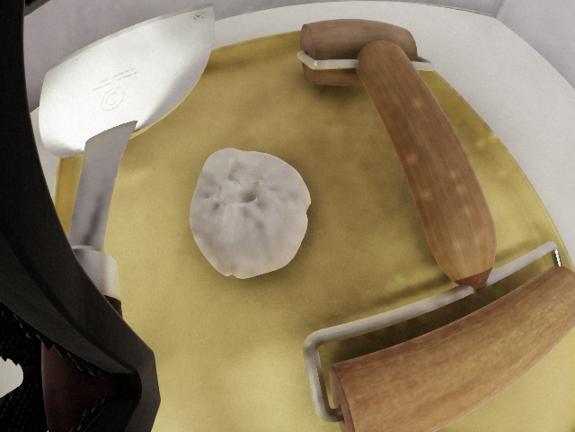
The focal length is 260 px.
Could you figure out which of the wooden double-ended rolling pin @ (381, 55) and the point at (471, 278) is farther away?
The wooden double-ended rolling pin @ (381, 55).
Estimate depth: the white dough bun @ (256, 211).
68 mm.
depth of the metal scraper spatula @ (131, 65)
79 mm.
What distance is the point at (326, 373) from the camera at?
72 mm.
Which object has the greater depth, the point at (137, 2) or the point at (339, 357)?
The point at (137, 2).
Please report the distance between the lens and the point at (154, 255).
89 mm.
